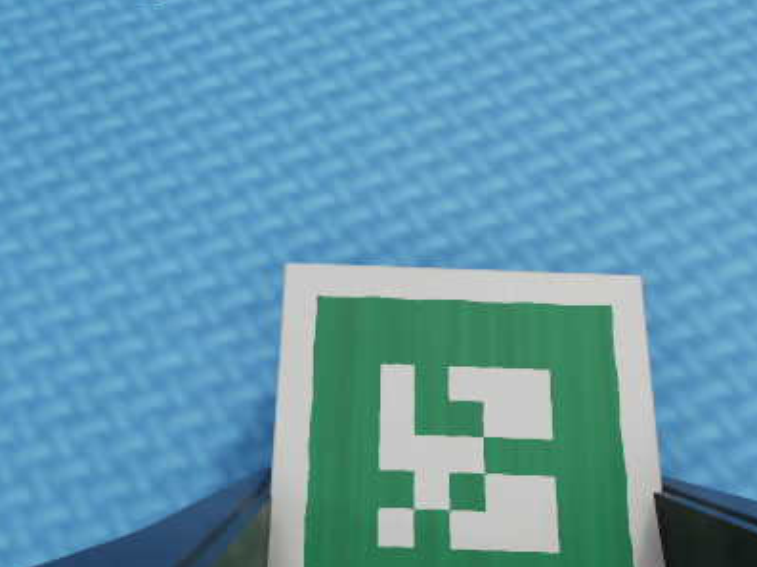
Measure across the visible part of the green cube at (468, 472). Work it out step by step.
Physical size ≈ 3.3 cm
Edge pixels: (271, 465), (661, 479)
Size in pixels = √((661 - 271)² + (479 - 465)²) = 390 px
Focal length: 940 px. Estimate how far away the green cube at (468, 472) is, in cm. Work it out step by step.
Depth = focal length · physical size / size in pixels = 940 · 3.3 / 390 = 8.0 cm
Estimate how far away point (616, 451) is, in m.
0.079
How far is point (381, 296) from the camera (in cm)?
8.5
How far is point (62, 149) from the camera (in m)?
0.138
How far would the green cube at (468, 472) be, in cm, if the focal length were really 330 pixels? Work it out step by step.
Depth = focal length · physical size / size in pixels = 330 · 3.3 / 390 = 2.8 cm
